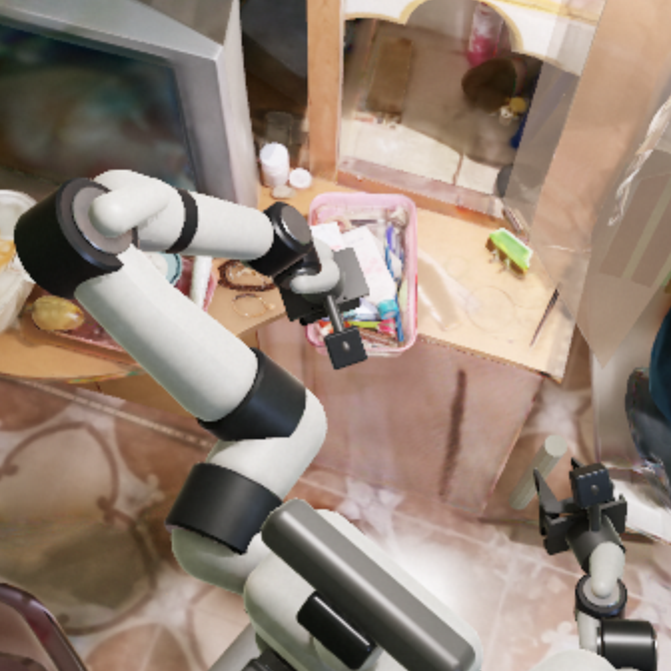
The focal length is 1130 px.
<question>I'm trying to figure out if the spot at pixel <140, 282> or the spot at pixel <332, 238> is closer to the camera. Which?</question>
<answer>The spot at pixel <140, 282></answer>
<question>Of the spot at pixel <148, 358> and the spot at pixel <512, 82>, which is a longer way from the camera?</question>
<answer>The spot at pixel <512, 82></answer>
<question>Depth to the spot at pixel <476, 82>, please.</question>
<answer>About 5.5 ft</answer>
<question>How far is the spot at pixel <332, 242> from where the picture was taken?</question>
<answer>About 5.1 ft</answer>
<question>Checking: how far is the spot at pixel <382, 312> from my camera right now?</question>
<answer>About 4.9 ft</answer>
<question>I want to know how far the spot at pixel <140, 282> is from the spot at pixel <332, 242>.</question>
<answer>About 2.0 ft</answer>
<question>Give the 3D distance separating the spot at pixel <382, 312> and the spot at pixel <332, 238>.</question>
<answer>About 0.4 ft</answer>
